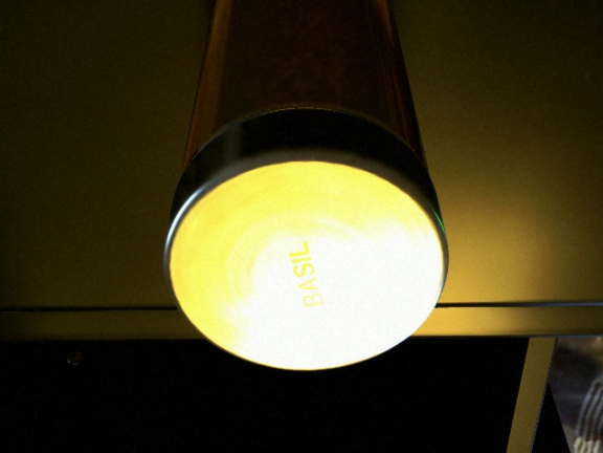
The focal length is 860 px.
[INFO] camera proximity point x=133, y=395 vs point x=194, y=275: point x=194, y=275
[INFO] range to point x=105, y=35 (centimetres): 20.6
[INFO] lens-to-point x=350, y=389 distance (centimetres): 44.0
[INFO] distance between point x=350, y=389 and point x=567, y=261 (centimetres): 21.1
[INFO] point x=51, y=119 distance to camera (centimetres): 22.0
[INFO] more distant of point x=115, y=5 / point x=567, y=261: point x=567, y=261
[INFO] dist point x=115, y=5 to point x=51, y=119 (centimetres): 3.7
